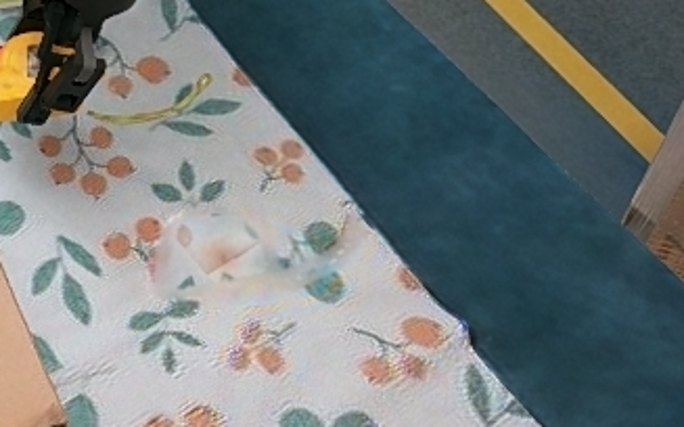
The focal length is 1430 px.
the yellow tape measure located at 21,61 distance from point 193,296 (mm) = 223
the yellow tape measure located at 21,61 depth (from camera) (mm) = 1041
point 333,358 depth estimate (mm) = 1089
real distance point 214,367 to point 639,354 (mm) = 327
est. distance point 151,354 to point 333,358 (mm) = 137
